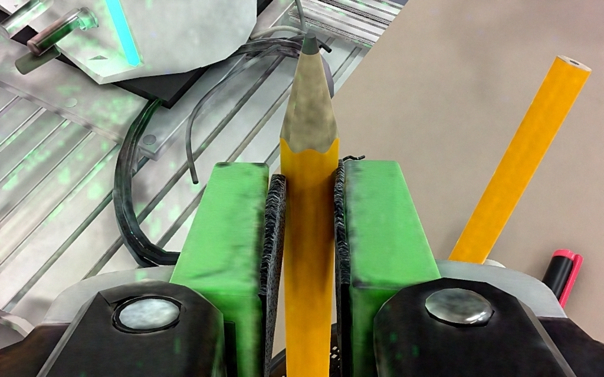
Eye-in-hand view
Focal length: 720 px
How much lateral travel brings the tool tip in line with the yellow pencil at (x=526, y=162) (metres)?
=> Right 0.045 m
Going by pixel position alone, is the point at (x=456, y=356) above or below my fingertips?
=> Below
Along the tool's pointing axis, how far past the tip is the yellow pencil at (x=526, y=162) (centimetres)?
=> 4.9 cm
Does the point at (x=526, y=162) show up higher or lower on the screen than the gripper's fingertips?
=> Higher
